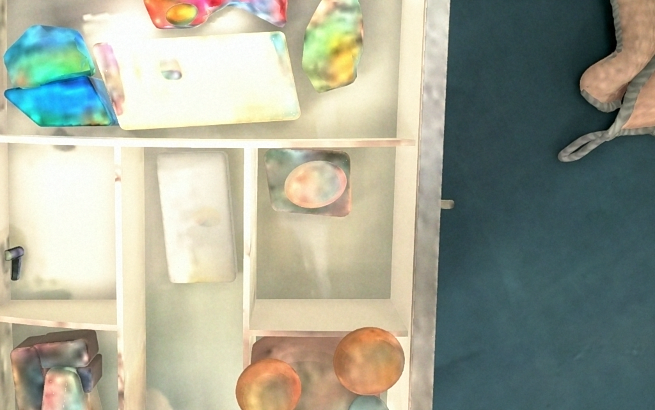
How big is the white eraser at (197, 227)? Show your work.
True size ≈ 4.3 cm
Opposite edges: (191, 151), (202, 283)
Apparent size = √((202 − 191)² + (283 − 151)²) = 132 px
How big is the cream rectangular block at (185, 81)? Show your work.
True size ≈ 5.7 cm
Opposite edges: (105, 86), (292, 75)
Apparent size = √((292 − 105)² + (86 − 75)²) = 187 px
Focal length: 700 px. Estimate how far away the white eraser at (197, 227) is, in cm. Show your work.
Distance = focal length × true size / apparent size = 700 × 4.3 / 132 = 22.8 cm
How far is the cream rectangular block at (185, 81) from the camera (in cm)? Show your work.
Distance = focal length × true size / apparent size = 700 × 5.7 / 187 = 21.3 cm
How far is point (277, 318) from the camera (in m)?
0.218
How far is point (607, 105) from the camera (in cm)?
44.2
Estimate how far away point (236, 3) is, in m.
0.222
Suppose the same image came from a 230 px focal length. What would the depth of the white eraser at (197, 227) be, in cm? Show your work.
Distance = focal length × true size / apparent size = 230 × 4.3 / 132 = 7.5 cm
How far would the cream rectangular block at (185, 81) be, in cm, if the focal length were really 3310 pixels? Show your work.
Distance = focal length × true size / apparent size = 3310 × 5.7 / 187 = 100.9 cm
